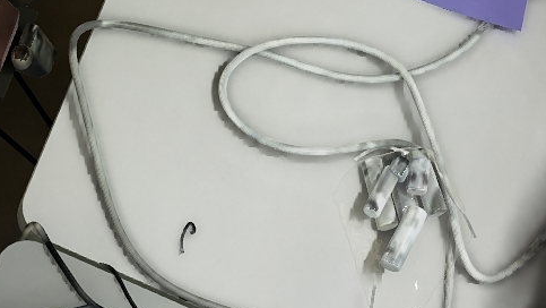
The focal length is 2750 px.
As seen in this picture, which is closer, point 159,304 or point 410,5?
point 159,304

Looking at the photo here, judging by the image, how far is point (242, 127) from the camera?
2859 mm

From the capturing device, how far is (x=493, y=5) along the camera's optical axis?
3020mm

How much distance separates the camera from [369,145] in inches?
113.36

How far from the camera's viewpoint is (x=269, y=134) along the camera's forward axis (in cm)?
288.8

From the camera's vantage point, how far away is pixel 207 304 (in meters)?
2.785

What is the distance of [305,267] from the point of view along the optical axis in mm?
2842

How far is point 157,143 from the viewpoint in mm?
2845

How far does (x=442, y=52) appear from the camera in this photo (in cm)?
298.7

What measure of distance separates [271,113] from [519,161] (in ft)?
0.918

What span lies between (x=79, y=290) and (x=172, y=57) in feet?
0.946

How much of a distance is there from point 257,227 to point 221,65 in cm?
18.3

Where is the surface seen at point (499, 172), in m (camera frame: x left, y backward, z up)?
(-0.243, -2.952, -0.020)

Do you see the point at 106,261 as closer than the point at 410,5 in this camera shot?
Yes

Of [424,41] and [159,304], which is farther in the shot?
[424,41]

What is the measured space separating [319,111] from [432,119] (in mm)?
128

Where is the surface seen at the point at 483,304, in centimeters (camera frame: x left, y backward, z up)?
(-22.1, -288.8, -15.7)

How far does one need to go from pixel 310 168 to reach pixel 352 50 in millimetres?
150

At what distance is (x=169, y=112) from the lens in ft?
9.391

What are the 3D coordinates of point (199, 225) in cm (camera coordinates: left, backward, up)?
(7.5, -282.4, -7.4)

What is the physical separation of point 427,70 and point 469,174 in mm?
120
